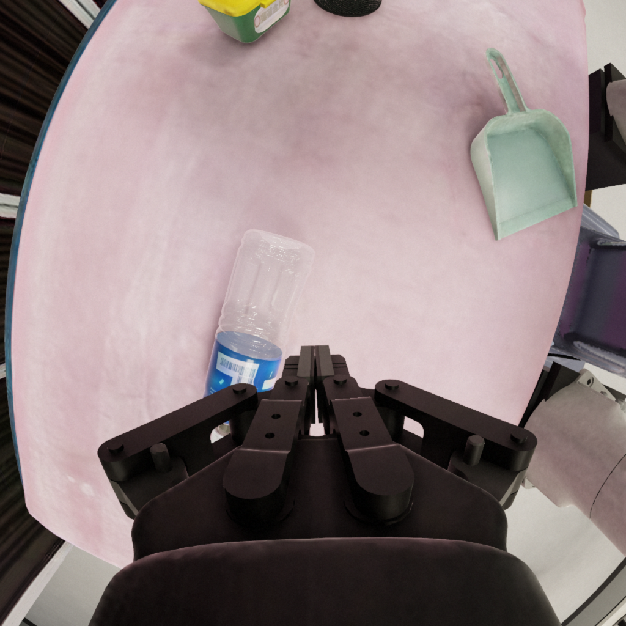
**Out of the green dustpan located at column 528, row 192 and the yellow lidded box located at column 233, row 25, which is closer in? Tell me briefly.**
The yellow lidded box is closer to the camera.

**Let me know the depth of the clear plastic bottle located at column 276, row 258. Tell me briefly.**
It's 9.6 inches away.

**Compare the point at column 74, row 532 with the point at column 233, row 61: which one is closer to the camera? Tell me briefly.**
Should be the point at column 233, row 61.

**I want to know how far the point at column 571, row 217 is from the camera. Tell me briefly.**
11.8 inches.

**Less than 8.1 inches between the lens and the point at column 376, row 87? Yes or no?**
no

